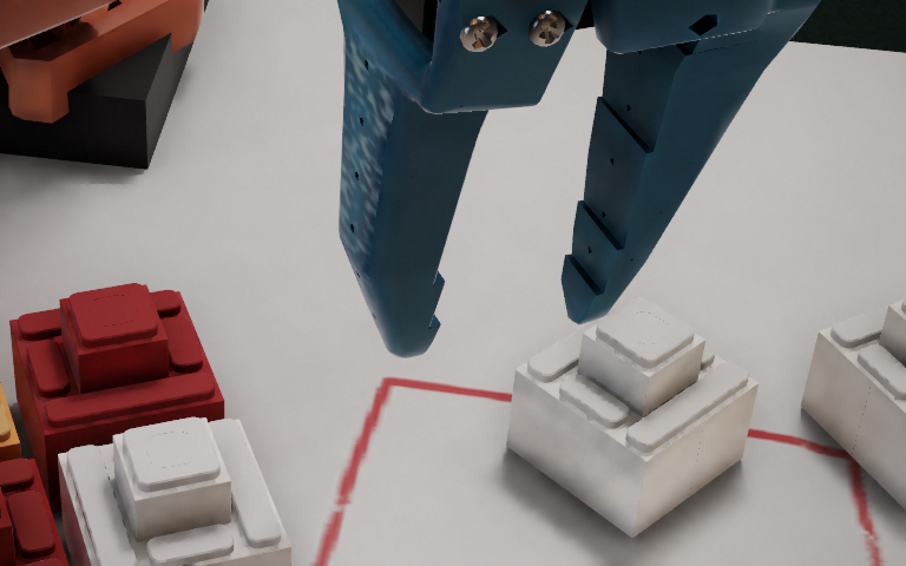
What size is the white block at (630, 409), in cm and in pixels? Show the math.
Real span ≈ 4.0 cm
Endpoints: (547, 348), (719, 475)
Apparent span = √((719 - 547)² + (475 - 348)²) = 214 px
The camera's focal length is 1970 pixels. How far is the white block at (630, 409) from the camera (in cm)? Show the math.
Distance = focal length × real span / apparent span = 1970 × 4.0 / 214 = 36.8 cm
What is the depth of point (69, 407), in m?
0.340
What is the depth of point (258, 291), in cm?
40.3
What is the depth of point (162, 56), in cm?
43.6
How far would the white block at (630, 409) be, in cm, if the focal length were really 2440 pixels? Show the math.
Distance = focal length × real span / apparent span = 2440 × 4.0 / 214 = 45.6 cm
